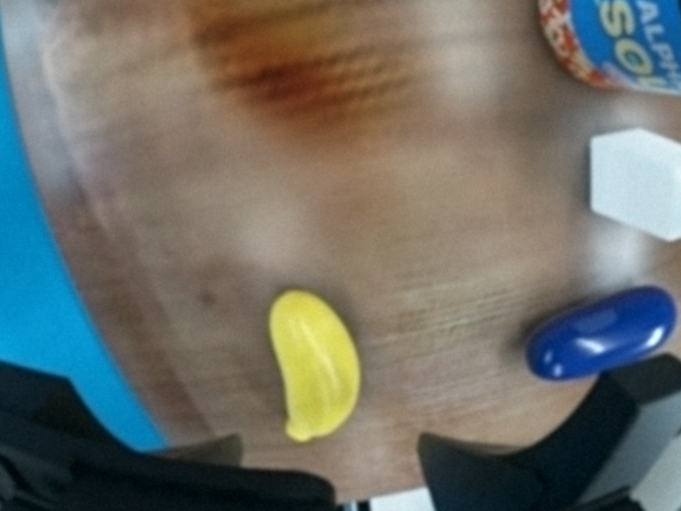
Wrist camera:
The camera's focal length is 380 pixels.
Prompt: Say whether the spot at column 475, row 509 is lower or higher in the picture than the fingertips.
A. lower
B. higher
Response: A

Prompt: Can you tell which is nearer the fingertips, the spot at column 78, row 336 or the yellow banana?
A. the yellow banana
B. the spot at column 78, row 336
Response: A

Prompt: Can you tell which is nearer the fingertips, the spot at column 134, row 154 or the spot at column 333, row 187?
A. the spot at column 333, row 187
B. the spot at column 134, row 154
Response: A

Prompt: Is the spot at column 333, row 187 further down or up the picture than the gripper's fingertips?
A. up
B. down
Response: A

